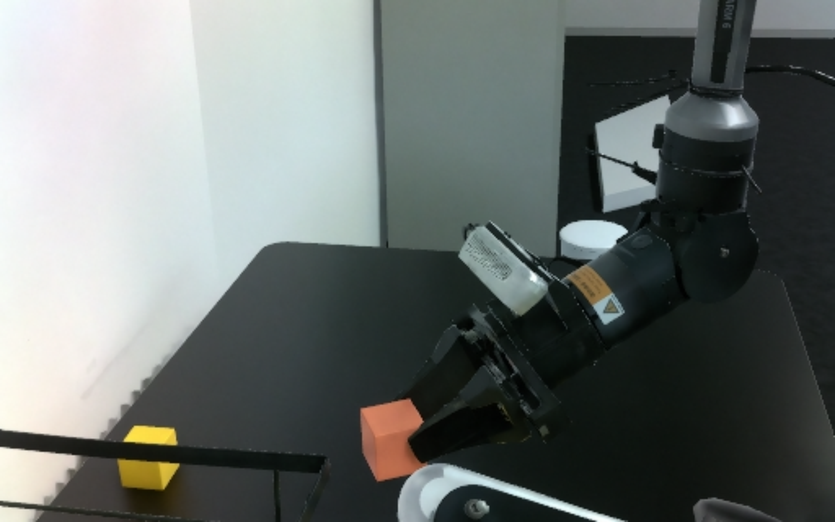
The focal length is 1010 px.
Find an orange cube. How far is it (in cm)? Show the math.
Location: (392, 454)
Edges: (386, 404), (401, 476)
Size in the image = √((401 − 386)² + (476 − 404)²) = 74 px
Actual size ≈ 4.8 cm
Distance = focal length × actual size / size in the image = 1010 × 4.8 / 74 = 65.5 cm
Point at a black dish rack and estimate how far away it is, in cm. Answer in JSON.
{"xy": [88, 444], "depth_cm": 62.1}
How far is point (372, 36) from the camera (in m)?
2.52
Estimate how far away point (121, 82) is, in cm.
106.1
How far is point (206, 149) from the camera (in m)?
1.33
